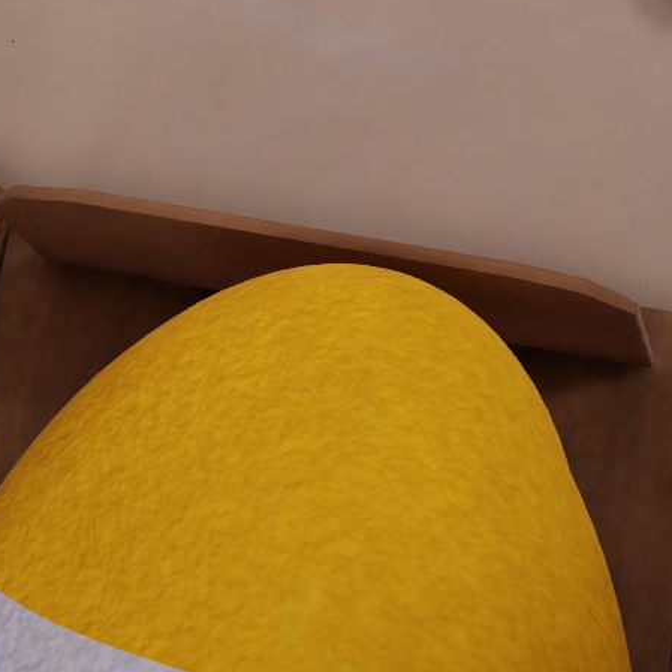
does the camera sit more than 0.2 m from the spot at (409, 460)
(Y/N) N
Need to know if the spot at (621, 584) is further from the camera than the spot at (533, 491). (Y/N) Y
Say the depth of the spot at (48, 309). Report lengths in meters. 0.154 m
Would you say the spot at (392, 6) is behind the spot at (195, 541), depth-wise, from the camera's view? (Y/N) Y
From this vantage point, how far off is the spot at (56, 32), in meters? 0.163 m
Straight-line distance, the spot at (48, 309) to the spot at (56, 32), in meters? 0.042 m
